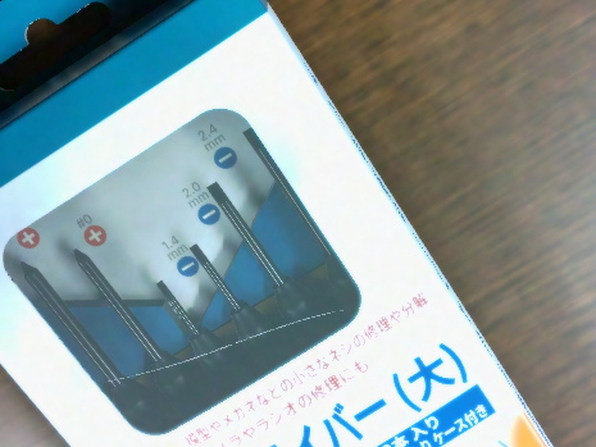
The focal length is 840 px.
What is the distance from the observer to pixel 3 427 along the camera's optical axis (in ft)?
0.602

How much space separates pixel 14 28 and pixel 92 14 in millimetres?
14

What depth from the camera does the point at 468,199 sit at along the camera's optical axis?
0.556 ft

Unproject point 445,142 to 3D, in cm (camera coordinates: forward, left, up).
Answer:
(16.6, -2.9, 1.6)

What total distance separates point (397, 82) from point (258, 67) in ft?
0.111

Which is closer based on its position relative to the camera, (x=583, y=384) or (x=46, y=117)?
(x=46, y=117)

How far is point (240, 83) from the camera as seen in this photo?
141mm

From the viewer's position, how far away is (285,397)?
157 mm

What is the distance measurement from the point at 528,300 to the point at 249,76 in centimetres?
7.9

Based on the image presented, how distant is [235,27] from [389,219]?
4.3 centimetres

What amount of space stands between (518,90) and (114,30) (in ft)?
0.256

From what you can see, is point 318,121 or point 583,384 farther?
point 583,384

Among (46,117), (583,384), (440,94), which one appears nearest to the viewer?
(46,117)

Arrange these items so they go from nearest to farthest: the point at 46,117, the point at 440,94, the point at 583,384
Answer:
the point at 46,117 → the point at 440,94 → the point at 583,384

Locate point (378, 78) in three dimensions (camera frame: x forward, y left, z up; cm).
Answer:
(16.2, -1.6, 2.8)

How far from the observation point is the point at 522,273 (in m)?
0.175

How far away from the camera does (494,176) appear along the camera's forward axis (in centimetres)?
16.8

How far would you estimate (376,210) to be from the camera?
14.8 cm

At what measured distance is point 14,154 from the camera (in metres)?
0.144

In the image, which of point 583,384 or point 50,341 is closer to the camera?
point 50,341

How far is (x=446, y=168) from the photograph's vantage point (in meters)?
0.167

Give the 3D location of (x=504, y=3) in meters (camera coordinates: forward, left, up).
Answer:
(0.158, -0.039, 0.042)
